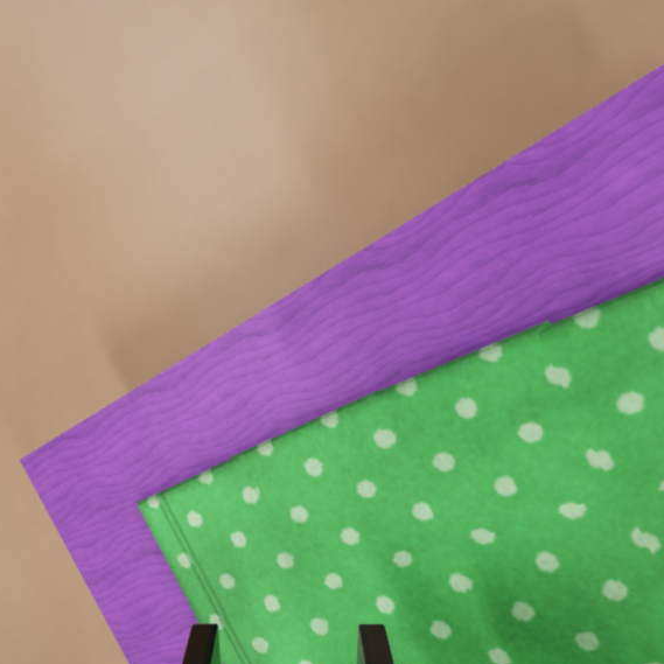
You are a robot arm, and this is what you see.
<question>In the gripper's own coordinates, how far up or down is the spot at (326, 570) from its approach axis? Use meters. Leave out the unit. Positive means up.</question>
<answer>-0.043</answer>
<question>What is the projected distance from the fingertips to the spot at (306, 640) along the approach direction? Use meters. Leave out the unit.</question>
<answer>0.077</answer>
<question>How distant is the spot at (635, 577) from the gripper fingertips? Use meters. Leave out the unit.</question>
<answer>0.144</answer>
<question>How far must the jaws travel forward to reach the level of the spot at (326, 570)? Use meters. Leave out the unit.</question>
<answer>0.078</answer>
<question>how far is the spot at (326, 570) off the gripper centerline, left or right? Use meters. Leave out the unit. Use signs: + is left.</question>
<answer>-0.017</answer>
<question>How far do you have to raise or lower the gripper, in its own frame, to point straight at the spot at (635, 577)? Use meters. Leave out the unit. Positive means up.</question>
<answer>-0.018</answer>
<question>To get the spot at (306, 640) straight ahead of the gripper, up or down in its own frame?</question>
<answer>down</answer>
